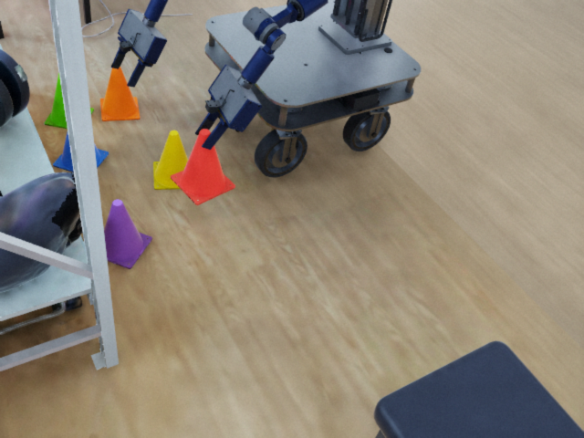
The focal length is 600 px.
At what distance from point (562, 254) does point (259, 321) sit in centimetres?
102.5

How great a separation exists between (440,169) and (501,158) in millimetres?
274

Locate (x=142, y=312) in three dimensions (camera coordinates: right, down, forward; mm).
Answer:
(-388, 243, 1566)

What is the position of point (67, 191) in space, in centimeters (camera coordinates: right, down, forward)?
(-44.6, -5.5, 120.0)

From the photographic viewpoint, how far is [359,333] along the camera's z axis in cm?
161.4

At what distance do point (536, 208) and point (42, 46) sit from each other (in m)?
1.938

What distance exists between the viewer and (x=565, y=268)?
6.202 ft

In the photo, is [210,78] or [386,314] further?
[210,78]

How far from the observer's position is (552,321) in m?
1.734

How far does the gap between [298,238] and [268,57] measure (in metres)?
0.613

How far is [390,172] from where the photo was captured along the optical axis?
82.60 inches

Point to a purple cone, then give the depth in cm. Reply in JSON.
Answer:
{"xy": [119, 231], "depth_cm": 161.5}

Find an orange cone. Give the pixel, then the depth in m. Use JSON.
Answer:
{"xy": [119, 103], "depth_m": 2.064}

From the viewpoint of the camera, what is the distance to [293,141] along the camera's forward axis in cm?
186.1

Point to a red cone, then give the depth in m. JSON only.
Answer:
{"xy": [194, 181], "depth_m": 1.566}

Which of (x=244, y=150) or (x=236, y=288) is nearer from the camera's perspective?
(x=236, y=288)

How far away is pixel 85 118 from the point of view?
36.59 inches

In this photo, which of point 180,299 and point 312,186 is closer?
point 180,299

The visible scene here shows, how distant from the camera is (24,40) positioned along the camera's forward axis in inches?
92.55

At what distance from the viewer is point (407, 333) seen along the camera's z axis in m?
1.635
